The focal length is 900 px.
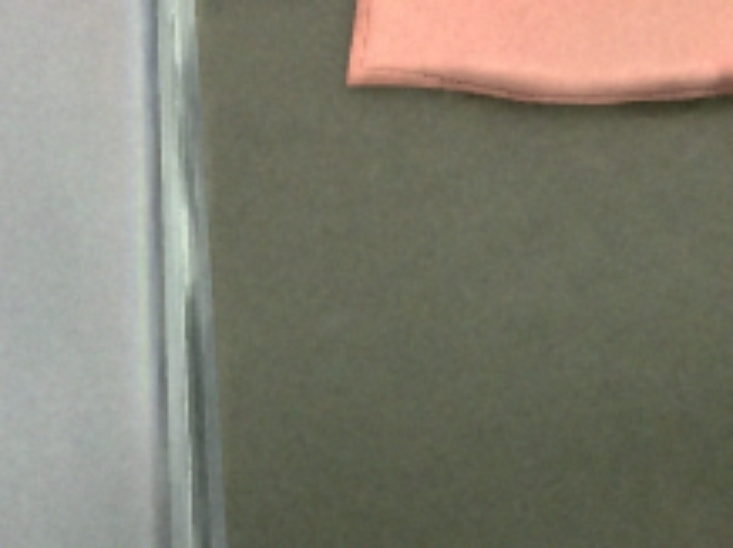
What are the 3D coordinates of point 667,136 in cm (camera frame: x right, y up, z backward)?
(16.1, 7.4, -46.7)

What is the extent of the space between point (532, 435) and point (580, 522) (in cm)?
4.3

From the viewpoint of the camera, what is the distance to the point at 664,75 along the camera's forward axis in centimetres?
46.3

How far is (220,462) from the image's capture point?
1.494 ft

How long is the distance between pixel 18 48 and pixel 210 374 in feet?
0.601

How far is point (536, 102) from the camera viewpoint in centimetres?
48.7

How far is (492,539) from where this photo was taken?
407mm

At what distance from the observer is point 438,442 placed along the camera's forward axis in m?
0.427

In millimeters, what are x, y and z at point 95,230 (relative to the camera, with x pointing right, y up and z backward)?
(-130, 22, -445)

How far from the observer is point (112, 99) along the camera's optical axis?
50.1 centimetres

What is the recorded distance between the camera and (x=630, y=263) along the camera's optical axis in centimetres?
44.4

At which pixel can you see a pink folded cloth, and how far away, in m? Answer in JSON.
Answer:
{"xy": [600, 25], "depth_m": 0.484}

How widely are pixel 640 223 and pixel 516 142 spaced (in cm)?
8.0

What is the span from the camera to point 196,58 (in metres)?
0.555
